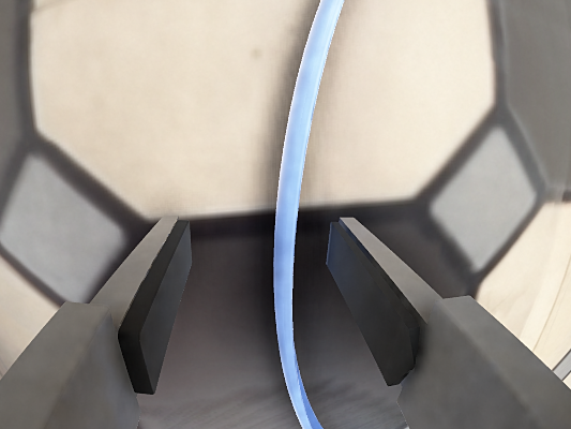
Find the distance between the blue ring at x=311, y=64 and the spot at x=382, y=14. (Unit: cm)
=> 3.6 centimetres.
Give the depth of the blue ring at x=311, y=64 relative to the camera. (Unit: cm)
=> 6.3 centimetres.
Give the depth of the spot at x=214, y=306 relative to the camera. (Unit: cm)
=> 9.9 centimetres.
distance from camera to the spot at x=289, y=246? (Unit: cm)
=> 7.4 centimetres.
